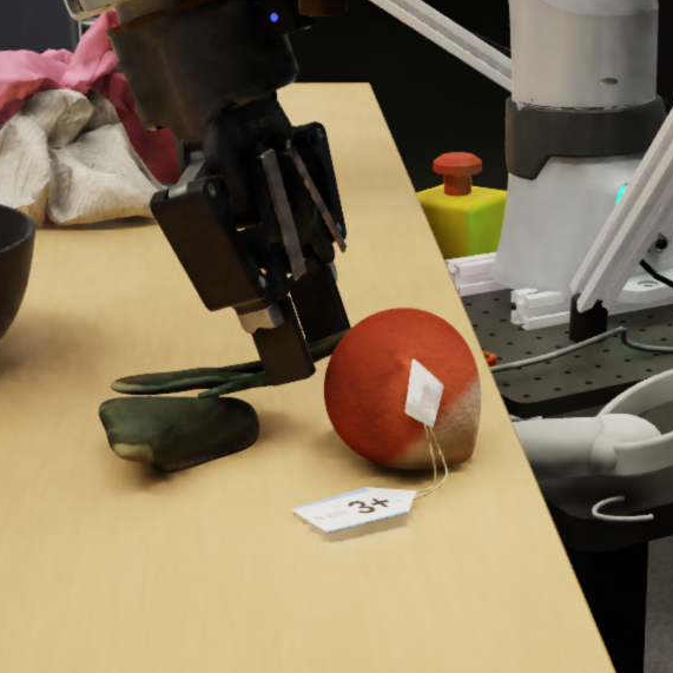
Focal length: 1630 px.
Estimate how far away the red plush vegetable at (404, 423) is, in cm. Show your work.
True size: about 6.9 cm
Edges: (327, 416), (478, 431)
Size in pixels = sqrt((478 - 327)^2 + (431 - 416)^2) = 152 px
Distance = focal length * true size / size in pixels = 1630 * 6.9 / 152 = 74.0 cm
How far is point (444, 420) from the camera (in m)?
0.71
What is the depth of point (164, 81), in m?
0.70
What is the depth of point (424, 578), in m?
0.63
